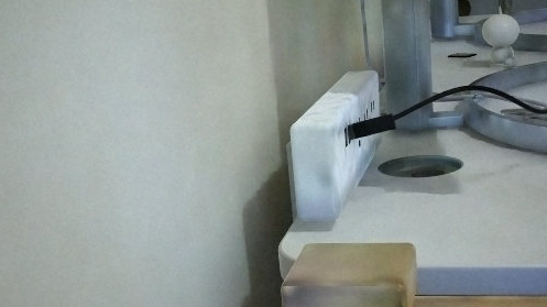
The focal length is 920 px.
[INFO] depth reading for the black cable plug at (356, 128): 0.637 m
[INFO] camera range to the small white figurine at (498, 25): 1.157 m
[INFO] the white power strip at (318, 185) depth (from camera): 0.597 m
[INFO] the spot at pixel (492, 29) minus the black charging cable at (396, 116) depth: 0.529 m
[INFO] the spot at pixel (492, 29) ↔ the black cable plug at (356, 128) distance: 0.583 m
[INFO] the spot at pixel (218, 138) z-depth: 0.586 m
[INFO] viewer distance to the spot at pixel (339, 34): 1.031 m
